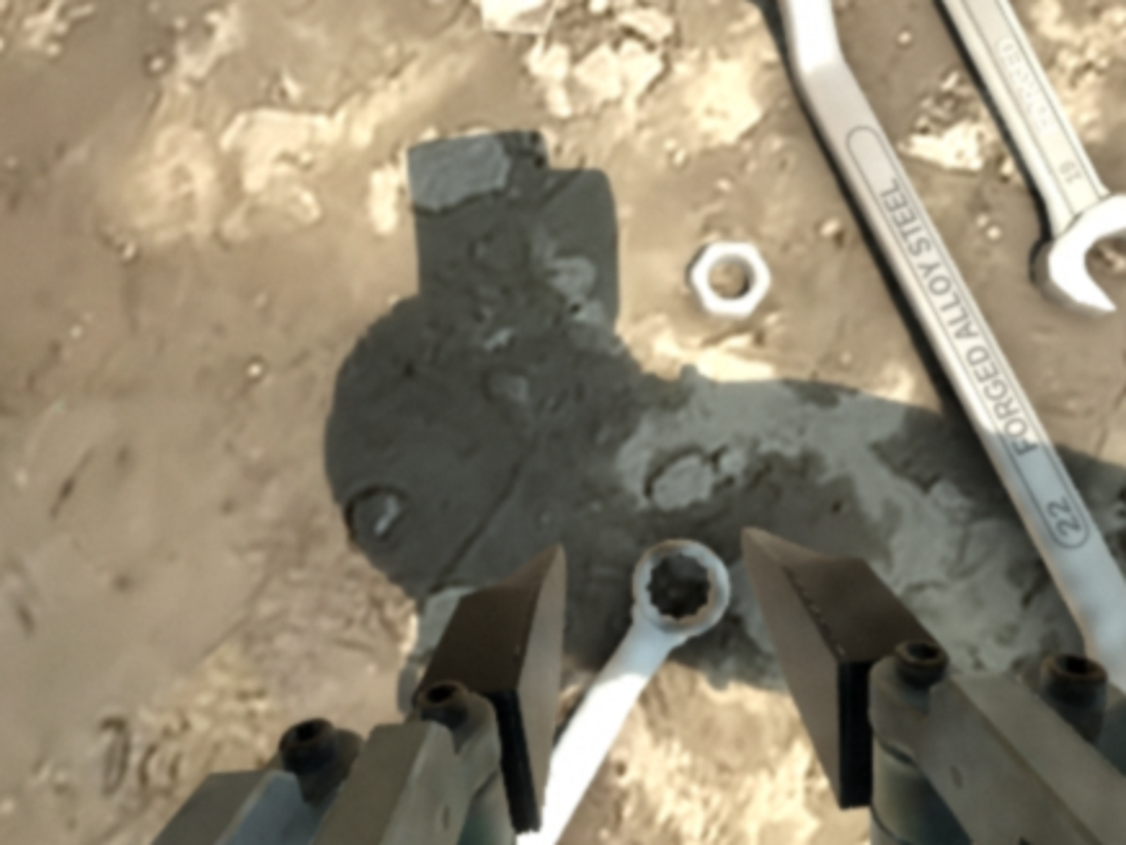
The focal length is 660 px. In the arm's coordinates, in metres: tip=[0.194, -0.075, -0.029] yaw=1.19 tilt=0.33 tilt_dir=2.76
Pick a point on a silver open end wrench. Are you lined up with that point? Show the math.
Silver open end wrench: pixel (1031, 107)
Spot straight below the gripper: (647, 534)
Offset right in the image ≈ 0.123 m
Offset up in the image ≈ 0.112 m
Image right, in the arm's axes = (cos(yaw), sin(yaw)) = (cos(1.19), sin(1.19)) = (0.372, 0.928)
Image up, in the arm's axes = (-sin(yaw), cos(yaw)) = (-0.928, 0.372)
Move = offset right × image right + offset up × image up = 0.123 × (0.372, 0.928) + 0.112 × (-0.928, 0.372) = (-0.058, 0.156) m
Target = tip + move = (0.194, -0.075) + (-0.058, 0.156) = (0.136, 0.081) m
Length of the move = √((-0.058)² + 0.156²) = 0.166 m
Lined up (within 0.02 m)? 0.166 ≥ 0.02, so no
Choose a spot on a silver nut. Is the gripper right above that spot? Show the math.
Silver nut: pixel (750, 251)
Spot straight below the gripper: (647, 534)
Offset right in the image ≈ 0.037 m
Offset up in the image ≈ 0.077 m
Image right, in the arm's axes = (cos(yaw), sin(yaw)) = (cos(1.19), sin(1.19)) = (0.372, 0.928)
Image up, in the arm's axes = (-sin(yaw), cos(yaw)) = (-0.928, 0.372)
Move = offset right × image right + offset up × image up = 0.037 × (0.372, 0.928) + 0.077 × (-0.928, 0.372) = (-0.058, 0.063) m
Target = tip + move = (0.194, -0.075) + (-0.058, 0.063) = (0.136, -0.012) m
Length of the move = √((-0.058)² + 0.063²) = 0.086 m
Lined up (within 0.02 m)? 0.086 ≥ 0.02, so no
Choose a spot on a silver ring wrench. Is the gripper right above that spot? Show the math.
Silver ring wrench: pixel (577, 768)
Spot straight below the gripper: (647, 534)
Offset right in the image ≈ -0.027 m
Offset up in the image ≈ -0.062 m
Image right, in the arm's axes = (cos(yaw), sin(yaw)) = (cos(1.19), sin(1.19)) = (0.372, 0.928)
Image up, in the arm's axes = (-sin(yaw), cos(yaw)) = (-0.928, 0.372)
Move = offset right × image right + offset up × image up = -0.027 × (0.372, 0.928) + (-0.062) × (-0.928, 0.372) = (0.047, -0.048) m
Target = tip + move = (0.194, -0.075) + (0.047, -0.048) = (0.241, -0.123) m
Length of the move = √(0.047² + (-0.048)²) = 0.067 m
Lined up (within 0.02 m)? 0.067 ≥ 0.02, so no
